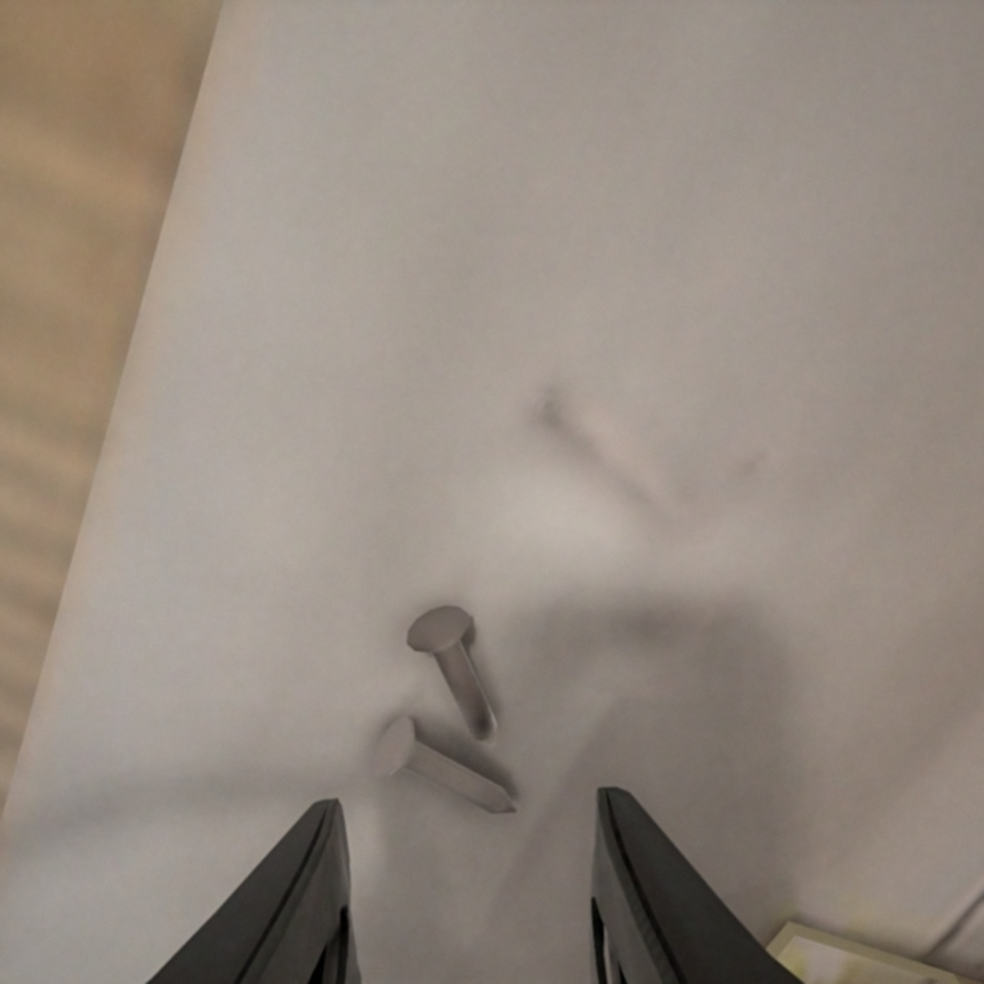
Operator: Give the two-axis move, ignoring depth, that centers the gripper on the spot at (651, 321).
[A] right 2 centimetres, then down 6 centimetres
[B] left 2 centimetres, then up 6 centimetres
[C] left 2 centimetres, then down 6 centimetres
[D] right 2 centimetres, then up 6 centimetres
Robot: D
Operator: Which way, up or down in its own camera frame, should the end effector shift to point directly at the spot at (659, 311)?
[A] down
[B] up
Robot: B
Operator: to point at the spot at (340, 547) how must the gripper move in left right and up down
[A] left 2 centimetres, then up 3 centimetres
[B] left 2 centimetres, then down 3 centimetres
Robot: A
Operator: Say whether the spot at (659, 311) is left of the gripper.
[A] Yes
[B] No
Robot: B
Operator: camera to the spot at (659, 311) distance pls
[A] 5 centimetres
[B] 9 centimetres
Robot: B
